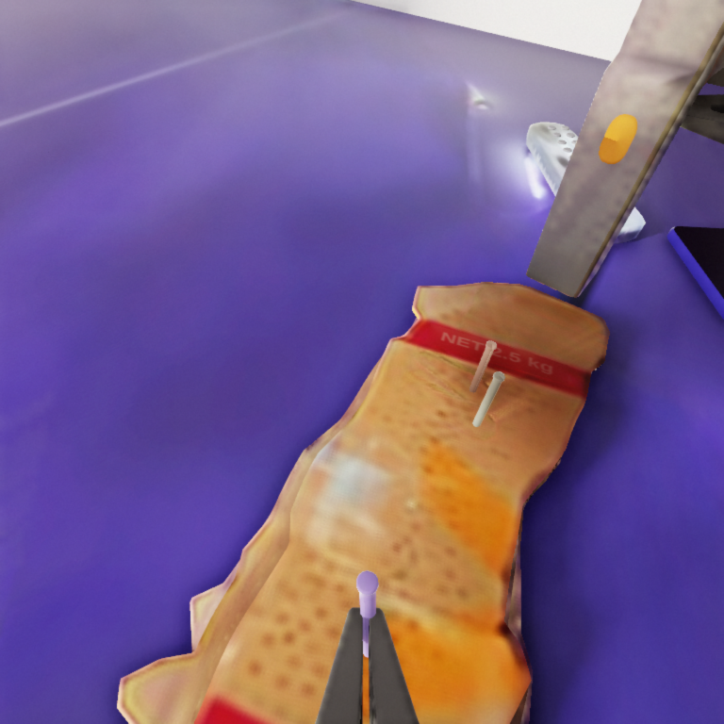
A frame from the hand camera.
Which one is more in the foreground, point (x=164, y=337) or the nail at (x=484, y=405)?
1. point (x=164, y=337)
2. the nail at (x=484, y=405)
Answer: 2
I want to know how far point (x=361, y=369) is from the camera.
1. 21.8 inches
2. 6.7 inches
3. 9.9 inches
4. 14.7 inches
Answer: 3
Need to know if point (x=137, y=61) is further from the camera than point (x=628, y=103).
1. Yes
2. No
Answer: 1
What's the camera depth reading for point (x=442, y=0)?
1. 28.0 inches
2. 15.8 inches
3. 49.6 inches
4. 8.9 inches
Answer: 1
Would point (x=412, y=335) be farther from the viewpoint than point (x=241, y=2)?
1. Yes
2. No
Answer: 2
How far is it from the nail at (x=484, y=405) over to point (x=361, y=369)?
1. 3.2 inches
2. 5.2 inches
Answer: 1
